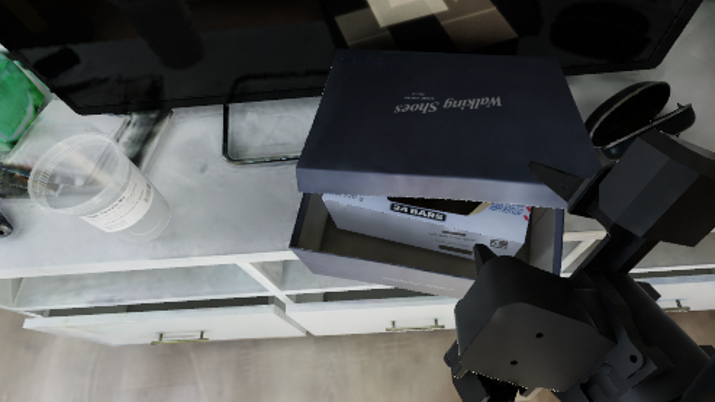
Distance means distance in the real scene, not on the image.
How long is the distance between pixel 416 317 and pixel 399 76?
520 mm

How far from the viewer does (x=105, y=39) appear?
1.947 feet

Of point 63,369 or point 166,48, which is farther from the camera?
point 63,369

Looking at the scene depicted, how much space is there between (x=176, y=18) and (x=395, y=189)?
38.8 cm

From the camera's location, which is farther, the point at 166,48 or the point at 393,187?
the point at 166,48

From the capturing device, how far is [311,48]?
1.959ft

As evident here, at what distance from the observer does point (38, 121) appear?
2.504 feet

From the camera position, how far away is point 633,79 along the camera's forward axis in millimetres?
650

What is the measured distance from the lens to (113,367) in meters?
1.160

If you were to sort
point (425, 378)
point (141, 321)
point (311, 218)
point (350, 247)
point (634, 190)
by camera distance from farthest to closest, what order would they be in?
point (425, 378)
point (141, 321)
point (350, 247)
point (311, 218)
point (634, 190)

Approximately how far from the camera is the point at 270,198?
634 millimetres

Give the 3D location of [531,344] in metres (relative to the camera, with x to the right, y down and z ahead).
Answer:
(0.076, 0.062, 0.158)

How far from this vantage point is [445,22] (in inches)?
21.92

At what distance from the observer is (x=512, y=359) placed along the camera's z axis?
164 mm

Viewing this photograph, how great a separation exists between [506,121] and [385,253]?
24.0 cm

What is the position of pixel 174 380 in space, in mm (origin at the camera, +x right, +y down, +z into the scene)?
(-506, 513, 1116)

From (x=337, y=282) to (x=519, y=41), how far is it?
1.670ft

